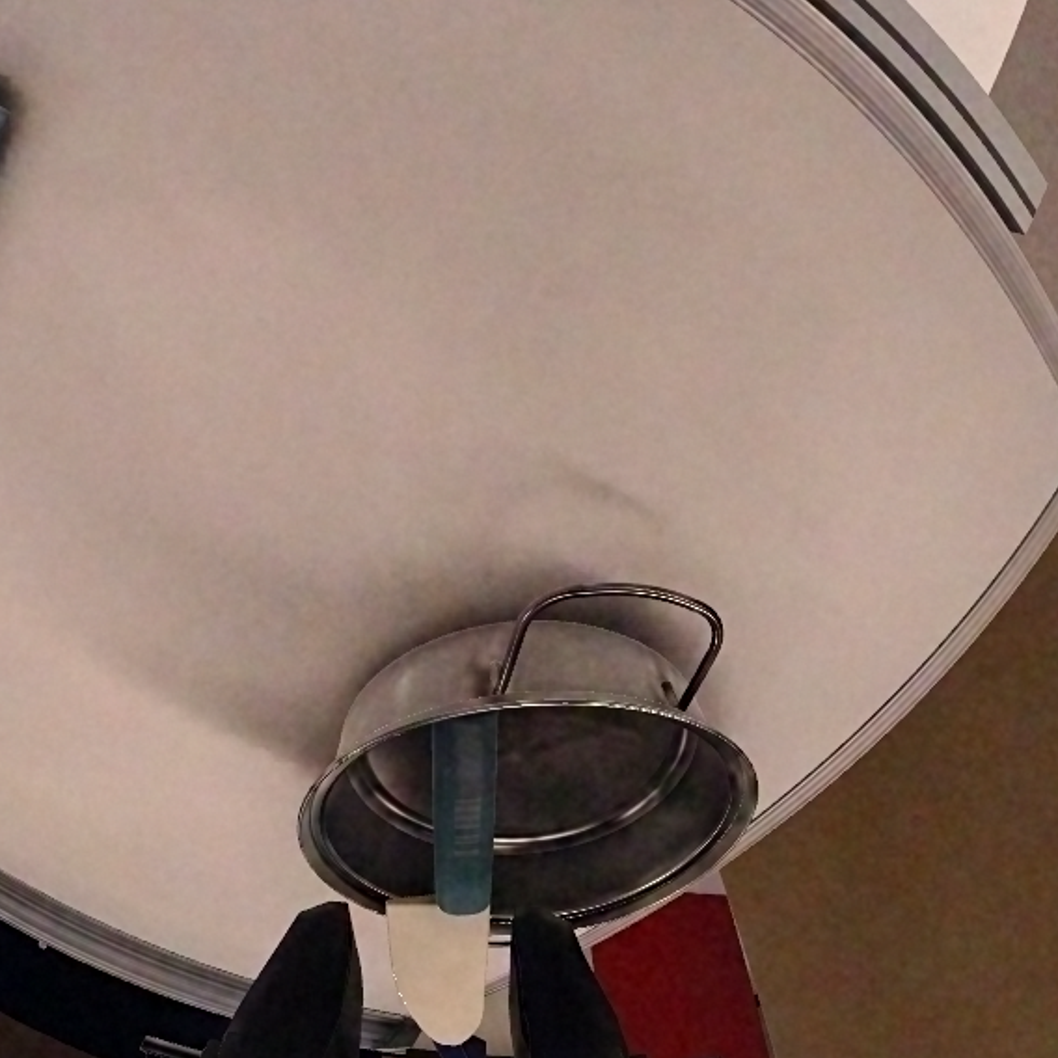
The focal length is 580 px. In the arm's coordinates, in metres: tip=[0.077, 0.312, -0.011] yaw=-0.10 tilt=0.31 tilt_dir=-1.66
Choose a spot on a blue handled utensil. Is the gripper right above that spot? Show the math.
Blue handled utensil: at (449, 921)
Going straight down, the gripper lands at: (438, 864)
Error right in the picture ≈ 0.001 m
Error up in the picture ≈ -0.023 m
Picture right, in the arm's axes = (cos(yaw), sin(yaw)) = (cos(-0.10), sin(-0.10)) = (0.995, -0.100)
Picture up, in the arm's axes = (-sin(yaw), cos(yaw)) = (0.100, 0.995)
Move = error right × picture right + error up × picture up = 0.001 × (0.995, -0.100) + (-0.023) × (0.100, 0.995) = (-0.001, -0.023) m
New position = tip + move = (0.077, 0.312) + (-0.001, -0.023) = (0.076, 0.289) m
Length of the move = √((-0.001)² + (-0.023)²) = 0.023 m
Lined up (within 0.02 m)? 0.023 ≥ 0.02, so no
